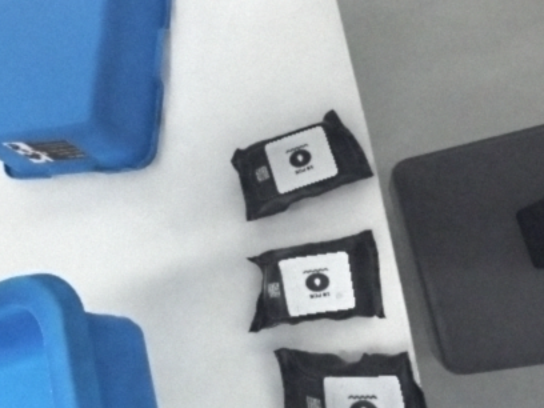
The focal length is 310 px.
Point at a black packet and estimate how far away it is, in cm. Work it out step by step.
Pixel: (395, 400)
Endpoints: (284, 395), (425, 398)
Size in the image = √((425 - 284)² + (398 - 395)²) = 141 px
Actual size ≈ 12.4 cm
Distance from the camera = focal length × actual size / size in the image = 310 × 12.4 / 141 = 27.3 cm
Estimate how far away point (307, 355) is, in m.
0.288
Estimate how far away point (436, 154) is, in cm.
83.0
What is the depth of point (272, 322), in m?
0.301
